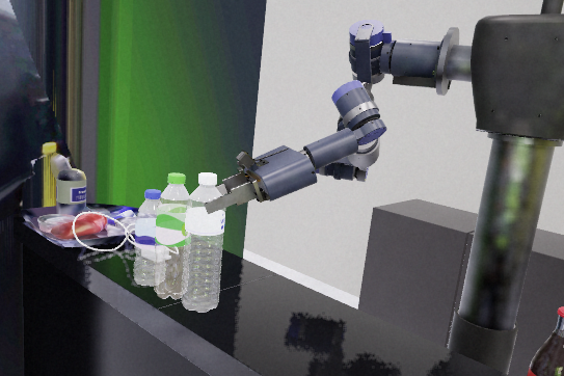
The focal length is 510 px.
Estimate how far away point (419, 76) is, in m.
1.37
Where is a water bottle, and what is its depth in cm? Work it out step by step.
Location: (208, 229)
Edges: (198, 311), (207, 184)
Apparent span = √((207 − 198)² + (311 − 184)²) = 127 px
Physical span ≈ 21.7 cm
Depth = focal length × physical span / apparent span = 510 × 21.7 / 127 = 87.1 cm
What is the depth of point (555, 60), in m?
1.10
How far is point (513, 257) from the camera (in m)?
1.25
